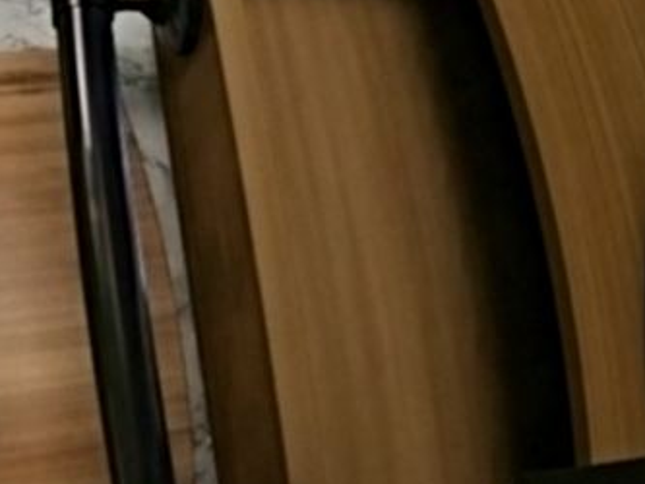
camera-to-point <115, 260> distance: 20.2cm
spatial distance point <545, 10> to point <266, 289>: 19.9cm
point <307, 258> depth (from camera): 31.3cm
camera distance difference point <239, 432> vs point <266, 289>: 3.2cm
distance from camera to point <545, 10>: 28.7cm
point <43, 20> z distance from camera: 30.0cm
